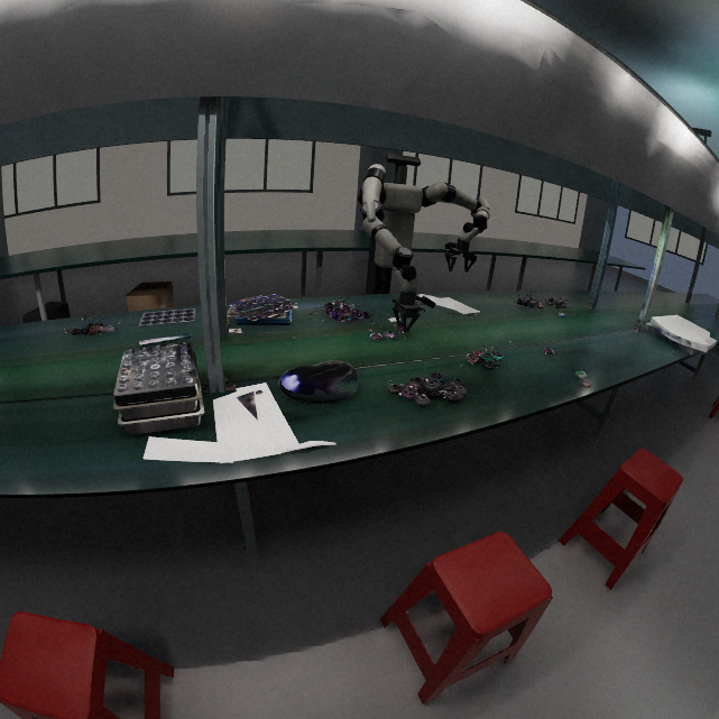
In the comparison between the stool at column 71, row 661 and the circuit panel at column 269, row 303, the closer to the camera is the stool.
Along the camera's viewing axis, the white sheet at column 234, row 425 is 80 cm out.
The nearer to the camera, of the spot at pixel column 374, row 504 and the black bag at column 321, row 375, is the black bag at column 321, row 375.
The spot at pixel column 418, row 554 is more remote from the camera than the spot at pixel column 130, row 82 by 84 cm.
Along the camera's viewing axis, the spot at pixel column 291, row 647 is 95 cm out.
